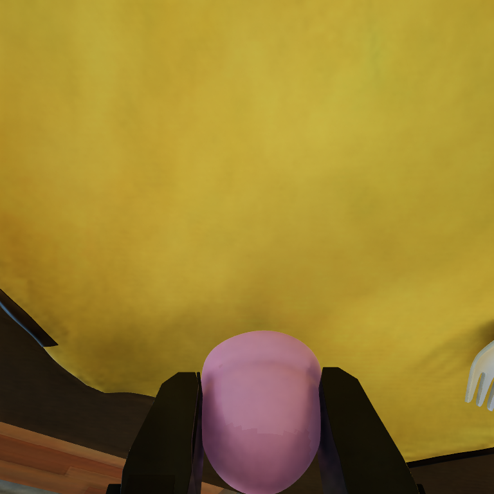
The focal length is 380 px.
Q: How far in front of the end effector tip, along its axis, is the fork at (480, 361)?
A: 0.02 m
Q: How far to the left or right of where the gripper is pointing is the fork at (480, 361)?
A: right by 0.09 m
